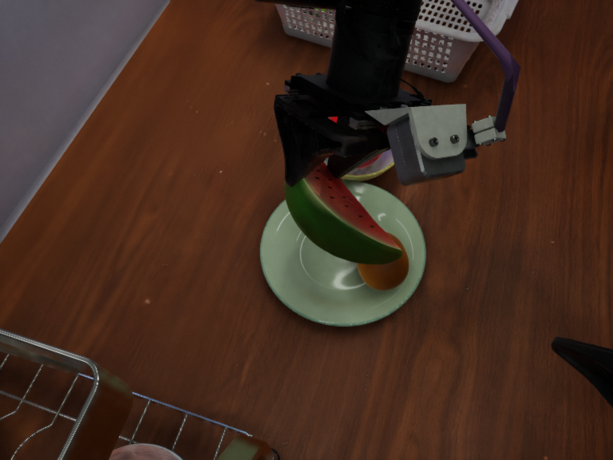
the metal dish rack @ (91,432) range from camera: 5.8in
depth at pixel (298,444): 18.9in
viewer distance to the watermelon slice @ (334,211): 16.4in
